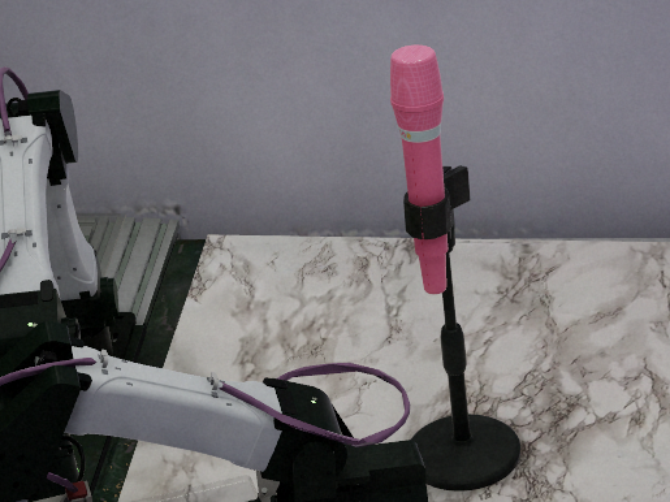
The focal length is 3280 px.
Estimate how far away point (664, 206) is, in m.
3.480
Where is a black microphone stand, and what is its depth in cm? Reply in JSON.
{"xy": [461, 459], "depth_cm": 314.6}
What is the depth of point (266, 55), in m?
3.453
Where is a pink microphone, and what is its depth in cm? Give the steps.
Pixel: (415, 69)
Edge pixels: (416, 45), (418, 205)
Span in pixels = √((418 - 416)² + (205 - 45)²) = 160 px
Physical span ≈ 14.9 cm
Distance from the camera = focal length × physical span / span in pixels = 3280 × 14.9 / 160 = 305.4 cm
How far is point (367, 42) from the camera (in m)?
3.427
